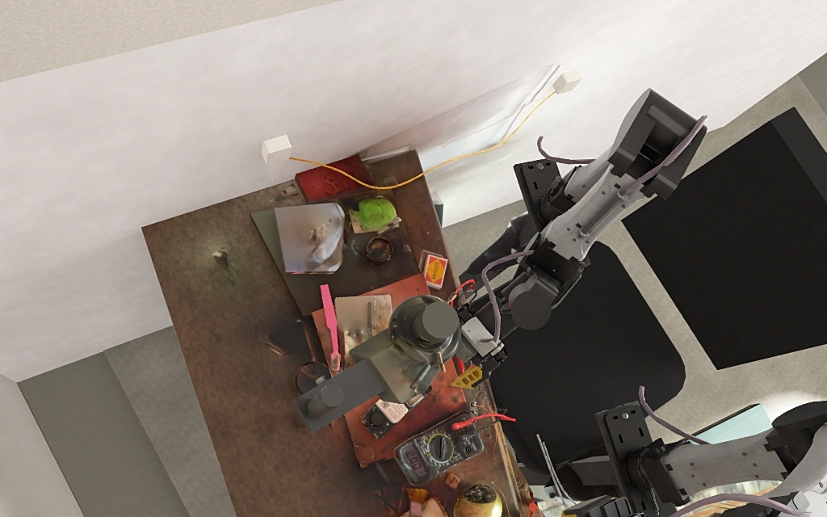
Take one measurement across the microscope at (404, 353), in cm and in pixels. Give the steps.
Real size ~ 22.8 cm
Opposite edges: (326, 425), (454, 308)
Size in pixels = sqrt((454 - 326)**2 + (425 - 308)**2) = 173 px
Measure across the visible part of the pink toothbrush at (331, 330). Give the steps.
Real size ~ 13.7 cm
Opposite edges: (325, 284), (337, 369)
Size in pixels = sqrt((337 - 325)**2 + (369 - 284)**2) = 86 px
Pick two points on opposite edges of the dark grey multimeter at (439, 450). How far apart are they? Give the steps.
Real size ~ 6.6 cm
Opposite edges: (428, 429), (449, 468)
Size in pixels = sqrt((449 - 428)**2 + (468 - 429)**2) = 44 px
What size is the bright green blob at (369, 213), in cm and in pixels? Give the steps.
Real size ~ 6.8 cm
Opposite edges: (355, 218), (393, 207)
Size in pixels = sqrt((393 - 355)**2 + (218 - 207)**2) = 40 px
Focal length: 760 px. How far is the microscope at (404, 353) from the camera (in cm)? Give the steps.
Depth = focal length * real size / size in pixels = 760 * 22.8 / 173 = 100.2 cm
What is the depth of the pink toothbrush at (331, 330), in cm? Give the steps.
Depth = focal length * real size / size in pixels = 760 * 13.7 / 86 = 121.1 cm
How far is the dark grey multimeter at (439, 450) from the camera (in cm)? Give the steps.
Depth = focal length * real size / size in pixels = 760 * 6.6 / 44 = 114.0 cm
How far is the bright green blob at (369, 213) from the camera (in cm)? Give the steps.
Depth = focal length * real size / size in pixels = 760 * 6.8 / 40 = 129.2 cm
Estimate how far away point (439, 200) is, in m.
1.747
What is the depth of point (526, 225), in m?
1.426
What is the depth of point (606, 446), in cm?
127.3
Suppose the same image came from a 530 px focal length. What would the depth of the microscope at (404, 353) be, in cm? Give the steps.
Depth = focal length * real size / size in pixels = 530 * 22.8 / 173 = 69.8 cm
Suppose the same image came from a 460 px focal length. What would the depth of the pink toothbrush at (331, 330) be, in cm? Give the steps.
Depth = focal length * real size / size in pixels = 460 * 13.7 / 86 = 73.3 cm
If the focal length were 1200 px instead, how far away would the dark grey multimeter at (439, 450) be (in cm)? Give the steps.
Depth = focal length * real size / size in pixels = 1200 * 6.6 / 44 = 180.0 cm
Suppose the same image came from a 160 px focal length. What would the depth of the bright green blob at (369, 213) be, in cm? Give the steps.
Depth = focal length * real size / size in pixels = 160 * 6.8 / 40 = 27.2 cm
